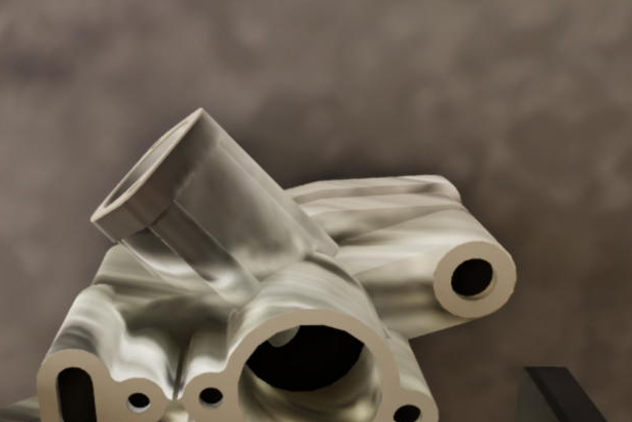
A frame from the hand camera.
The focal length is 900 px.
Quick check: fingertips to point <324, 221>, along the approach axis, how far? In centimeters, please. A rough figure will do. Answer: 4
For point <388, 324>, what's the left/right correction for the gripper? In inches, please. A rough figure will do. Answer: 1 right
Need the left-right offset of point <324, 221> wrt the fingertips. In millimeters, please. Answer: 16 right
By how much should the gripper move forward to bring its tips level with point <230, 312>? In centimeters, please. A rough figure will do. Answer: 1
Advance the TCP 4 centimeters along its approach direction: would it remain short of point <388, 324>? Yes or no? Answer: no
